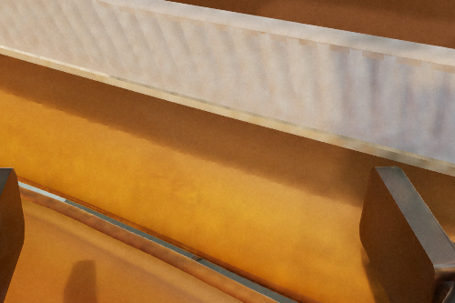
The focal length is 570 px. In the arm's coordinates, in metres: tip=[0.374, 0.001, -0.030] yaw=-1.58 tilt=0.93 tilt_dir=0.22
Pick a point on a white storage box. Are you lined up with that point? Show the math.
White storage box: at (19, 5)
Going straight down, the gripper lands at: (211, 197)
Offset right in the image: about -0.042 m
Offset up in the image: about 0.044 m
Image right, in the arm's axes = (cos(yaw), sin(yaw)) = (cos(-1.58), sin(-1.58)) = (-0.009, -1.000)
Image up, in the arm's axes = (-sin(yaw), cos(yaw)) = (1.000, -0.009)
Move = offset right * image right + offset up * image up = -0.042 * (-0.009, -1.000) + 0.044 * (1.000, -0.009) = (0.044, 0.042) m
Target = tip + move = (0.374, 0.001) + (0.044, 0.042) = (0.418, 0.043) m
Distance to move = sqrt(0.044^2 + 0.042^2) = 0.061 m
Lined up (within 0.02 m)? 0.061 >= 0.02, so no
